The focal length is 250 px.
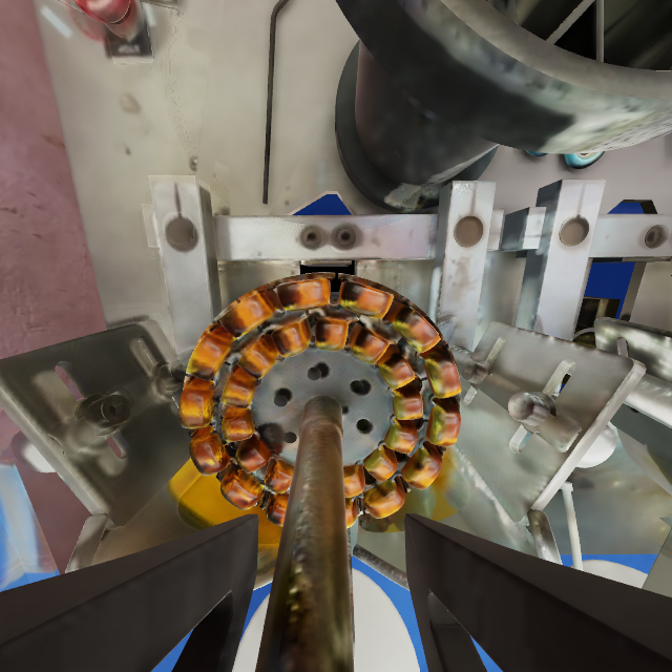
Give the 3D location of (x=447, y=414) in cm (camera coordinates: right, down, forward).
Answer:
(5.1, 3.5, 11.1)

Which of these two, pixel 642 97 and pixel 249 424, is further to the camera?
pixel 249 424

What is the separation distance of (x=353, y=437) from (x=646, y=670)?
11.1 centimetres

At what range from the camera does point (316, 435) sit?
89 millimetres

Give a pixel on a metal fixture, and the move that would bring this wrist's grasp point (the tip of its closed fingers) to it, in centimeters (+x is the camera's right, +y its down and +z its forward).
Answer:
(551, 302), offset (16.1, -7.5, 12.2)

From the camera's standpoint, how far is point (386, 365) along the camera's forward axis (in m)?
0.11

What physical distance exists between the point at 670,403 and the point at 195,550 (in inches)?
7.53

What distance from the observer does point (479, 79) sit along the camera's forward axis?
5.3 centimetres

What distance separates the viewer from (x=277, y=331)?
0.10 metres

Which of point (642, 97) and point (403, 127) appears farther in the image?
point (403, 127)

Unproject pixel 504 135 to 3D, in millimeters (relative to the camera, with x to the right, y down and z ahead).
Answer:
(45, -53, 65)

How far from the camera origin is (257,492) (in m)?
0.12

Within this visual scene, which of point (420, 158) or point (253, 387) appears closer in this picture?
point (253, 387)

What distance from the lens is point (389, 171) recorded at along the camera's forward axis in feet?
0.58

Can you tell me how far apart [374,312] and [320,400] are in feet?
0.15

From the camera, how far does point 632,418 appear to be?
0.15 metres

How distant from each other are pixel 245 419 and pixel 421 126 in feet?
0.52

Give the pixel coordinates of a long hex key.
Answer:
(272, 42)

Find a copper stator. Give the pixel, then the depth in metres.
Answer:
(326, 410), 0.104 metres

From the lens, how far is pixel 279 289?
3.81 inches
